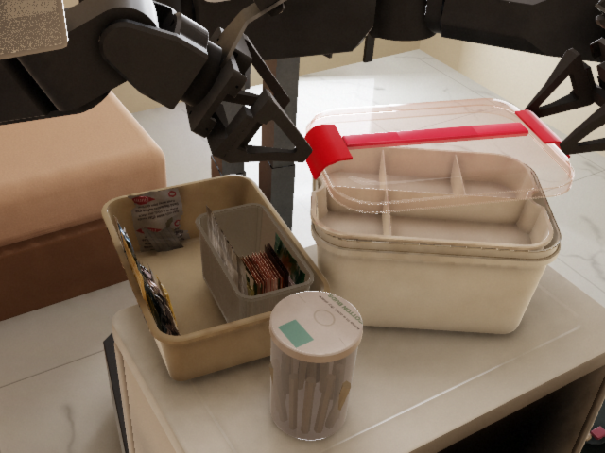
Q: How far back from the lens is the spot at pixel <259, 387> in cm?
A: It's roughly 72.6cm from the lens.
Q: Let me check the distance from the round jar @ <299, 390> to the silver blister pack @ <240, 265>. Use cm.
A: roughly 14.2cm
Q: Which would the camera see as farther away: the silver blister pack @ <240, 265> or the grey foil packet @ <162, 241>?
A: The farther one is the grey foil packet.
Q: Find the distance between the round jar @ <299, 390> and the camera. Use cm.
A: Roughly 63.7cm.
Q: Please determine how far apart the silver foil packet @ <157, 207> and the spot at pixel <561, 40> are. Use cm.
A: I'd say 61.7cm.
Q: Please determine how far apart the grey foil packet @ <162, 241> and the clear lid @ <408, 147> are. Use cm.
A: About 32.2cm, straight-line.
